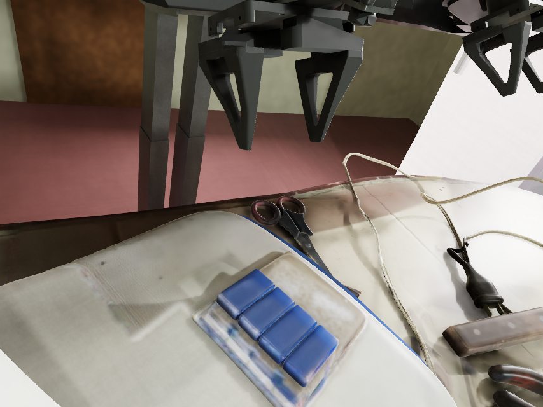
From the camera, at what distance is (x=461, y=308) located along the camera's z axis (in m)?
0.38

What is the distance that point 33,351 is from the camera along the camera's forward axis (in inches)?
7.70

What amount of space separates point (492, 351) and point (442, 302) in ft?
0.19

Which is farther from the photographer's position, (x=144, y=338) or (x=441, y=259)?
(x=441, y=259)

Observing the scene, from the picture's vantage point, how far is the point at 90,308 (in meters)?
0.22

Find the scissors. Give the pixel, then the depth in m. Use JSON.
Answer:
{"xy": [287, 219], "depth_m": 0.407}

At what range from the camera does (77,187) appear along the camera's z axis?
1995 millimetres

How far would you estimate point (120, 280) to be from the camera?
0.800 ft

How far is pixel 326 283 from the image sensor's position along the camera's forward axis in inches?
11.12

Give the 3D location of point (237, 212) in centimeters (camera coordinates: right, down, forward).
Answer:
(-3.9, 1.0, 41.5)

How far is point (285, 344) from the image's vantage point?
0.736ft

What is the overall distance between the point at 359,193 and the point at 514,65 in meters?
0.23

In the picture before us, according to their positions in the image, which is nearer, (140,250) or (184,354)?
(184,354)

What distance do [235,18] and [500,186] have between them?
55.0cm

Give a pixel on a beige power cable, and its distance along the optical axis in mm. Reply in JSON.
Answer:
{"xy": [449, 221], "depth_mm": 499}

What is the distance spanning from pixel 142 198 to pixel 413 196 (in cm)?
70.4

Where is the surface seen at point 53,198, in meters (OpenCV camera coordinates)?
(-1.128, -0.028, 1.889)

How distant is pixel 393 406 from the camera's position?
0.737ft

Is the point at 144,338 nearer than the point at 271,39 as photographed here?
Yes

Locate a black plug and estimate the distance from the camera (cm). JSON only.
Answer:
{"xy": [487, 299], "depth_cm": 38.1}
